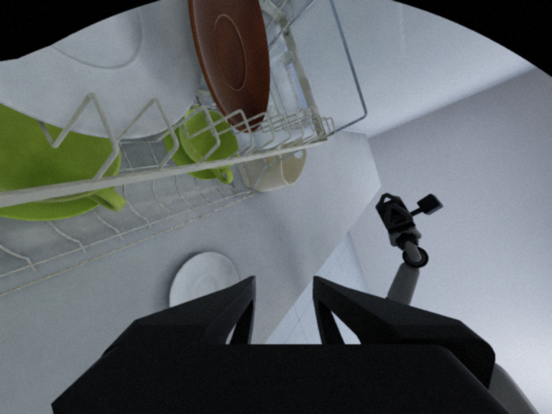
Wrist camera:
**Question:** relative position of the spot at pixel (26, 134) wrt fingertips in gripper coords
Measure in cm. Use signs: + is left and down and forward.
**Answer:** (25.9, -10.6, 10.0)

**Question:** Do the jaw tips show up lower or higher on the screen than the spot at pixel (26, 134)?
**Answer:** lower

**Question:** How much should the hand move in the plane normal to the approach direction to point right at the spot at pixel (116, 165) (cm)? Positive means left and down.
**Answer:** (18.3, -7.5)

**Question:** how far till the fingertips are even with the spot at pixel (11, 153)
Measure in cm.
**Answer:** 8.9

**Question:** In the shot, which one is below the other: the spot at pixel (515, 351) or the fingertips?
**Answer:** the spot at pixel (515, 351)

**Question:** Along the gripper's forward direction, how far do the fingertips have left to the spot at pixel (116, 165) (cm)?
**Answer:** 11.3

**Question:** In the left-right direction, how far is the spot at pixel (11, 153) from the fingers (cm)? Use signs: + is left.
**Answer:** 26.3

